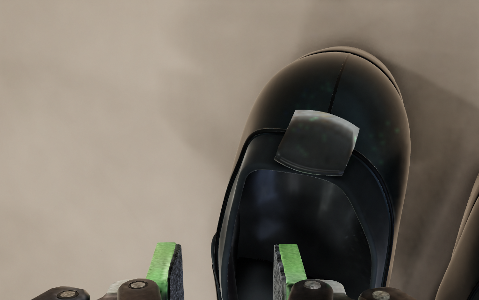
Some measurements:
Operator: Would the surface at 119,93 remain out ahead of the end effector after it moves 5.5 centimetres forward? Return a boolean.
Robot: true
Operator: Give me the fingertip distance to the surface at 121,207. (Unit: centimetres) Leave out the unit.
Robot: 14.8
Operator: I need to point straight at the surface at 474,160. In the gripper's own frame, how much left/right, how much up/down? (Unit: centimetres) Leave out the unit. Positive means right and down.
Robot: 11.8, -3.2
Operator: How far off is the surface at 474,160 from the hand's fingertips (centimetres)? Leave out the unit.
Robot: 13.7
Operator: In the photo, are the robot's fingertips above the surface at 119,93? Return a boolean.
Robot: false
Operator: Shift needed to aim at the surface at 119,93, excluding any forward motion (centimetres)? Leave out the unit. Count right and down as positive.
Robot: -6.4, -6.1
